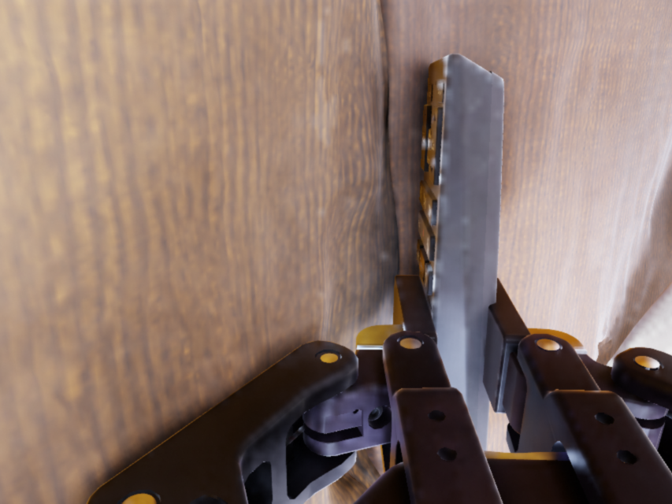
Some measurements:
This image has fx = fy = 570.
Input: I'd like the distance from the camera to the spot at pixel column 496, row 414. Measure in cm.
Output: Maybe 22.2 cm.
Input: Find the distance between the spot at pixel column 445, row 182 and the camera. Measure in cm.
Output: It's roughly 13.2 cm from the lens.
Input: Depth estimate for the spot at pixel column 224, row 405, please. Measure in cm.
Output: About 10.2 cm from the camera.
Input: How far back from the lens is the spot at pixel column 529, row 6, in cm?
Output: Close to 17.2 cm.
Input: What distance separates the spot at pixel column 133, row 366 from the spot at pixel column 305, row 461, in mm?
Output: ~48 mm
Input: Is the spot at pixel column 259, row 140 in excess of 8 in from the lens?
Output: no
